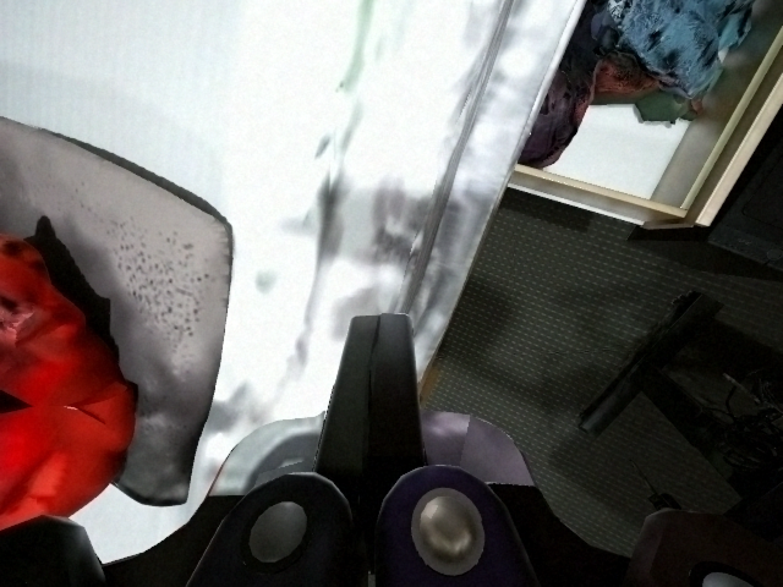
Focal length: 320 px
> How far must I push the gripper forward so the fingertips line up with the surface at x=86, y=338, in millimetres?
118 millimetres along the approach axis.
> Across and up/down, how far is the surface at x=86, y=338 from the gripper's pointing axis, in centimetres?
Shift 20.1 centimetres left and 7.4 centimetres down.
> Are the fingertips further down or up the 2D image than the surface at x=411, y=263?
The fingertips are further down in the 2D image.
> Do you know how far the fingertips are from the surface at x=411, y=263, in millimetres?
145 millimetres away.
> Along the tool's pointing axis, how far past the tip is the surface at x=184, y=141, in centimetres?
Roughly 18.7 centimetres.
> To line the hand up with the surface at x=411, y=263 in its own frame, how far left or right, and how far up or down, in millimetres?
Move 16 millimetres right and 29 millimetres down.
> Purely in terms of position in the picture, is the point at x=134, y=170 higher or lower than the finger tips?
The point at x=134, y=170 is higher in the picture.
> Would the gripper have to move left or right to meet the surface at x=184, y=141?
Going by the photo, left.
